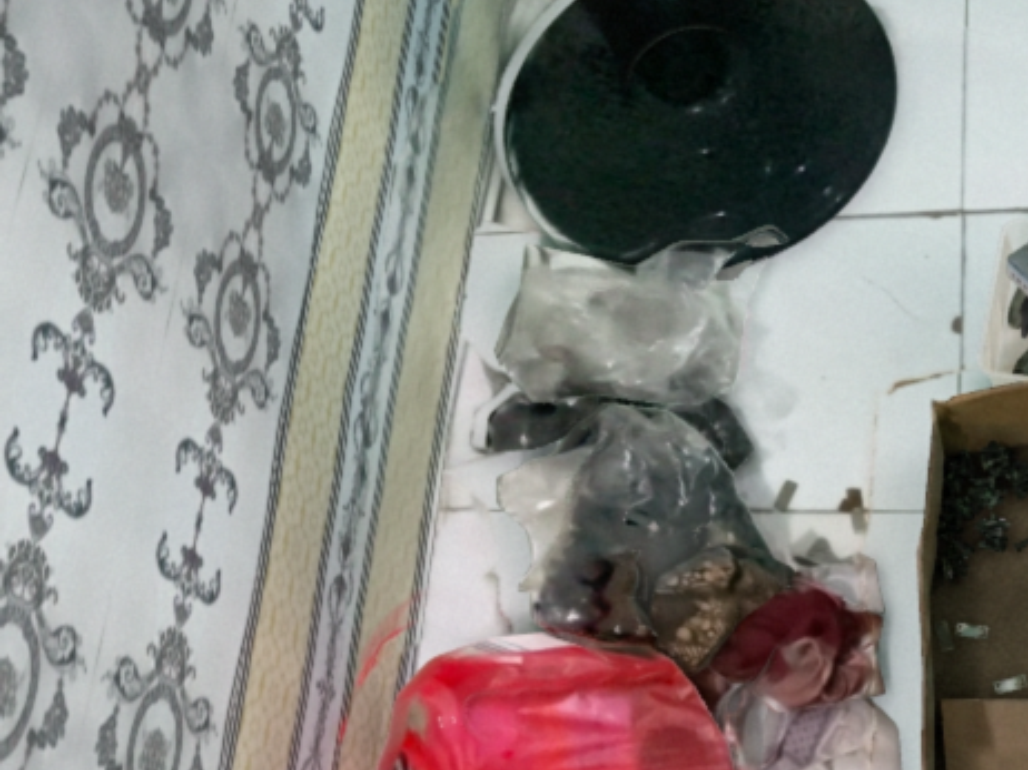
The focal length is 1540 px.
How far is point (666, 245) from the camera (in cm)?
158.2
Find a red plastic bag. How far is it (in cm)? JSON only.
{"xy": [577, 766], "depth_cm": 130.1}
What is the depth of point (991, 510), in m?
1.434
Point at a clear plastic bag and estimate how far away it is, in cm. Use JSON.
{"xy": [575, 303], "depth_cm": 149.3}
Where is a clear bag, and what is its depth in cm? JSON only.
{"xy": [630, 528], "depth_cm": 142.8}
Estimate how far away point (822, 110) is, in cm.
160.0
